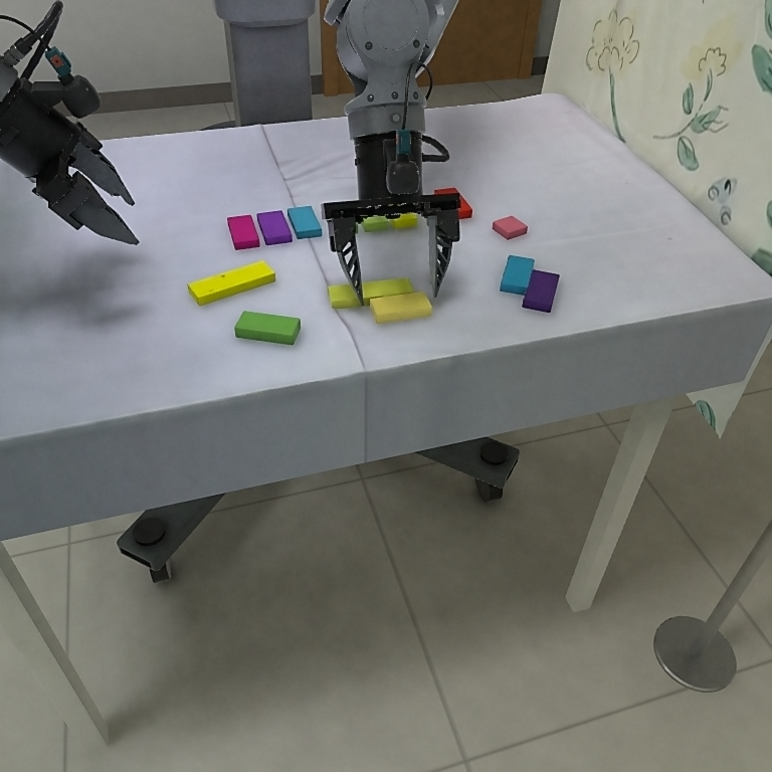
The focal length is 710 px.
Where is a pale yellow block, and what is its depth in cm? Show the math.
Pixel: (411, 307)
Edge pixels: (372, 311), (430, 303)
Size in pixels = sqrt((430 - 372)**2 + (311 - 303)**2) = 59 px
True size ~ 6.2 cm
Depth = focal length * true size / size in pixels = 710 * 6.2 / 59 = 74.6 cm
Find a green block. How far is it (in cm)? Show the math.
Pixel: (283, 329)
Edge pixels: (236, 323), (299, 332)
Size in pixels = sqrt((299 - 236)**2 + (332 - 323)**2) = 64 px
True size ~ 6.3 cm
Depth = focal length * true size / size in pixels = 710 * 6.3 / 64 = 69.9 cm
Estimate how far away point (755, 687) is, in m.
1.226
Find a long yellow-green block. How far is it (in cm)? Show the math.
Pixel: (378, 288)
Edge pixels: (328, 298), (412, 289)
Size in pixels = sqrt((412 - 328)**2 + (298 - 289)**2) = 84 px
True size ~ 9.2 cm
Depth = focal length * true size / size in pixels = 710 * 9.2 / 84 = 77.8 cm
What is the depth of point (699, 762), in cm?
113.3
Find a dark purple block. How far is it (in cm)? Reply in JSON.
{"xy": [537, 299], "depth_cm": 76.1}
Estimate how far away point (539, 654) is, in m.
1.259
